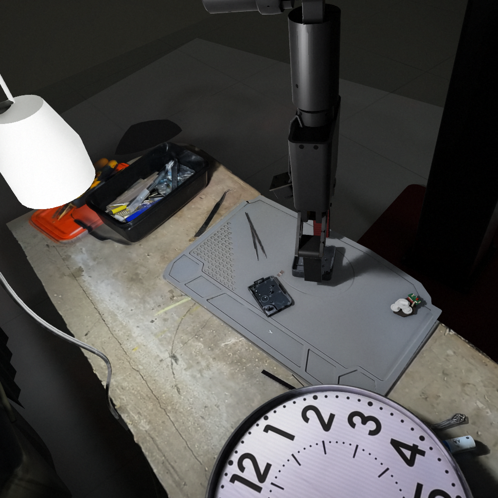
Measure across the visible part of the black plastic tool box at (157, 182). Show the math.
Physical size: about 19.5 cm
Edge pixels: (105, 224), (194, 153)
Size in the image = sqrt((194 - 105)^2 + (224 - 153)^2) = 114 px
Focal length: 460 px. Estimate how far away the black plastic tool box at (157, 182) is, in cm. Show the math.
Depth = focal length * physical size / size in the image = 460 * 19.5 / 114 = 78.7 cm
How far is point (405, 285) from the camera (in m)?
0.622
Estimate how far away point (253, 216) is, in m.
0.747
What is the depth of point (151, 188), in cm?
77.8
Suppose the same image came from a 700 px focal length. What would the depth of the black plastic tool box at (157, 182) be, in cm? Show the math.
Depth = focal length * physical size / size in the image = 700 * 19.5 / 114 = 119.7 cm
